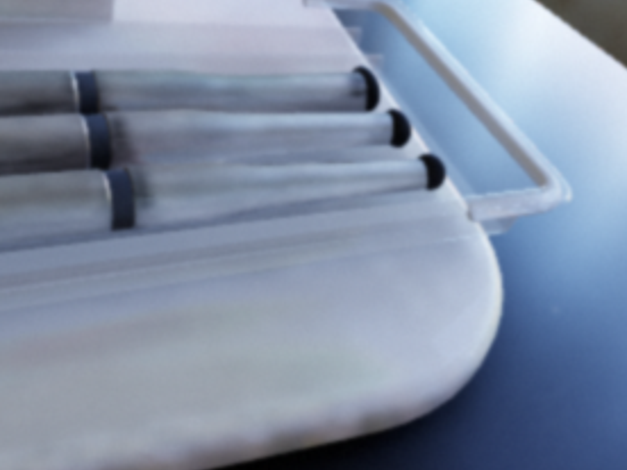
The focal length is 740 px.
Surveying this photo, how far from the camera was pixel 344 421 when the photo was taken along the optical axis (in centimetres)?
11.5

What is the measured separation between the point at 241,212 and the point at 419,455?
5.1 cm

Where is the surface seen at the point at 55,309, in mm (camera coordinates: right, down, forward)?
(-38, 11, 118)

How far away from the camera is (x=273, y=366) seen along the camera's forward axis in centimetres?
11.8

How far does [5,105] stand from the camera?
134mm

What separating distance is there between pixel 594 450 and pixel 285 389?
0.059 m

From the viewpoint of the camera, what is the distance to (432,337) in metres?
0.128

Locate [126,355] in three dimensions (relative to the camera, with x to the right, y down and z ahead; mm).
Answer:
(-27, 18, 115)

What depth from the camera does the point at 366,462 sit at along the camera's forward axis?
0.120m

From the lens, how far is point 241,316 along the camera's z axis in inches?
4.89

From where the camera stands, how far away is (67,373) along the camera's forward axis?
4.35 inches

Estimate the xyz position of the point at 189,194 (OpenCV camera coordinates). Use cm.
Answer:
(-2.0, -0.7, 12.5)

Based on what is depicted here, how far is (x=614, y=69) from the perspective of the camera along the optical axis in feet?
0.867

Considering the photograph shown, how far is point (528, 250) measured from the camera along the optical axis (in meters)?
0.170
